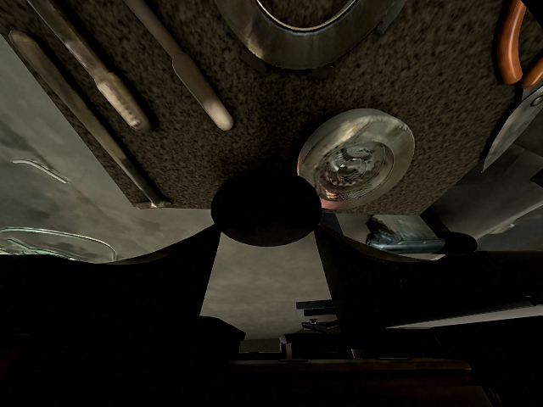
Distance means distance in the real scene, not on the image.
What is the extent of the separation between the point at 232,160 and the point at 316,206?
9.7 centimetres

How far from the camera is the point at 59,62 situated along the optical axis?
0.110 metres

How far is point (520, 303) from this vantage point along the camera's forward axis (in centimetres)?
3.0

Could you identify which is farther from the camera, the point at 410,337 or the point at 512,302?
the point at 410,337

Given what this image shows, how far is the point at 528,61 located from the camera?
0.384 feet

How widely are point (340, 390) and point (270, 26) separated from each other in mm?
148

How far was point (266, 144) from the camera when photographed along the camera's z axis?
15.6cm

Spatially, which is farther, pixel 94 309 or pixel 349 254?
pixel 349 254

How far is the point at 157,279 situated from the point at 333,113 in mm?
164

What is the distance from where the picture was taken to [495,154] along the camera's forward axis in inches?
6.42

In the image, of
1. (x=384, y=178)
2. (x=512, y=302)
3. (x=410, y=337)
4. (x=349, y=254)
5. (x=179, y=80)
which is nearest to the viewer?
(x=512, y=302)

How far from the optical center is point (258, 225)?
0.449 feet

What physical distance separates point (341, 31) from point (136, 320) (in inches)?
6.00

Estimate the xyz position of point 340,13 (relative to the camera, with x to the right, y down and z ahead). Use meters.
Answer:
(0.038, -0.106, 0.090)

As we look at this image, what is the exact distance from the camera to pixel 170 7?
9.5cm

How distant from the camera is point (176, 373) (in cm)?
2.4

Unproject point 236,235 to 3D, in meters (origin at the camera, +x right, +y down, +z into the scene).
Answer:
(-0.032, 0.029, 0.150)
